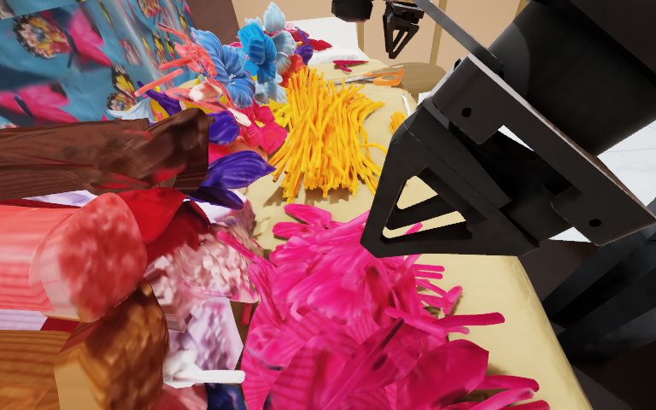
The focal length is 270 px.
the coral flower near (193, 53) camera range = 30 centimeters
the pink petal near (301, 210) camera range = 37 centimeters
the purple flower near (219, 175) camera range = 25 centimeters
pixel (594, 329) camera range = 57 centimeters
